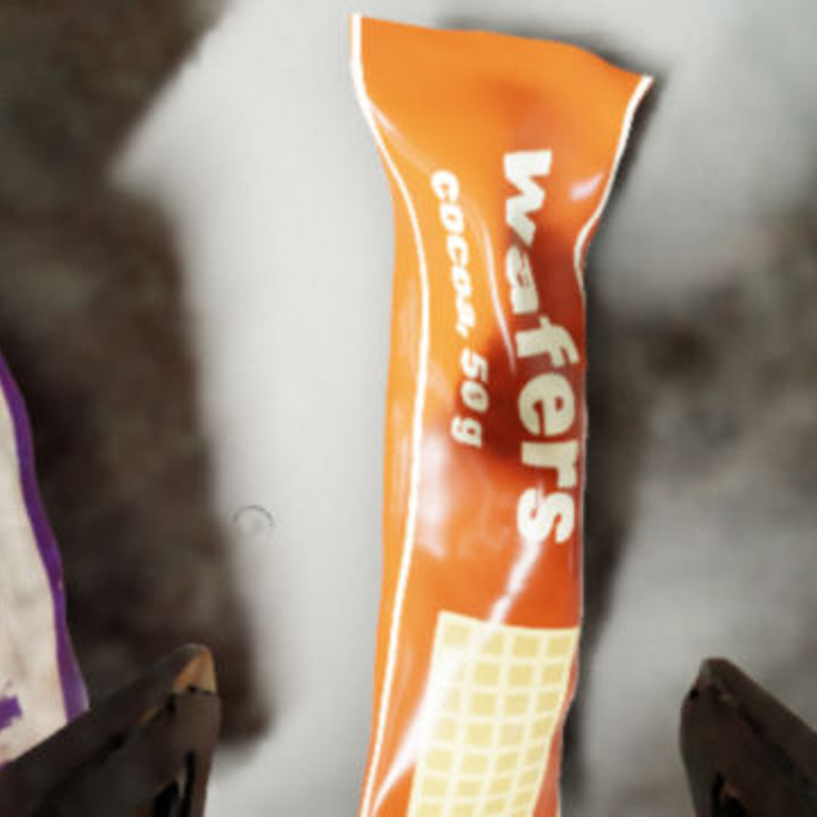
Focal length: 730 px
- I need to point straight at the surface at (200,10). How much left/right, how much up/down?
- left: 4.6 cm, up: 8.3 cm
- Operator question: how far should I jog the arm left/right and up/down to center on the surface at (200,287)?
- left: 5.1 cm, up: 3.6 cm
- I need the approach-axis distance from the fingertips to the surface at (225,763).
- 5.0 cm
- need the TCP aimed at the surface at (225,763), camera frame up or down?
- down
- After going 3 cm forward, am I still short of the surface at (200,287)? Return a boolean.
- true
- How far ahead along the tool axis is the surface at (200,10) from the TCP?
- 7.6 cm
